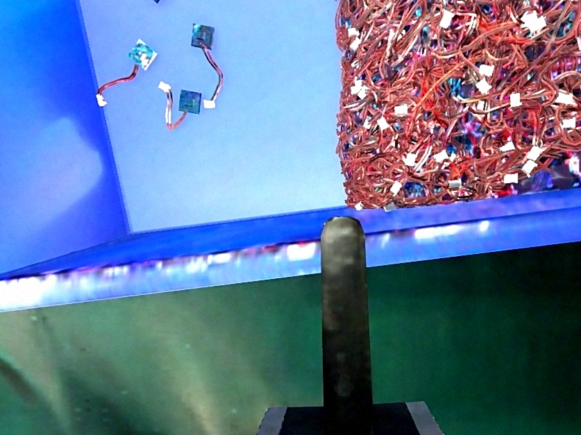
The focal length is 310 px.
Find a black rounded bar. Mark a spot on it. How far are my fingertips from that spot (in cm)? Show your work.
Where the fingertips would meet: pixel (346, 429), depth ≈ 8.1 cm
Black rounded bar: pixel (347, 368), depth ≈ 7.5 cm
Forward = object depth - fingertip depth = 7.5 - 8.1 = -0.6 cm
Right of the fingertips ≈ 0.0 cm
Down from the fingertips ≈ -1.9 cm
Straight-line distance = sqrt(forward^2 + right^2 + down^2) = sqrt((-0.6)^2 + 0.0^2 + (-1.9)^2) = 2.0 cm
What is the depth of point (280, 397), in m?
0.183
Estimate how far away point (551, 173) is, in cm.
13.0
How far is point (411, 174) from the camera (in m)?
0.128
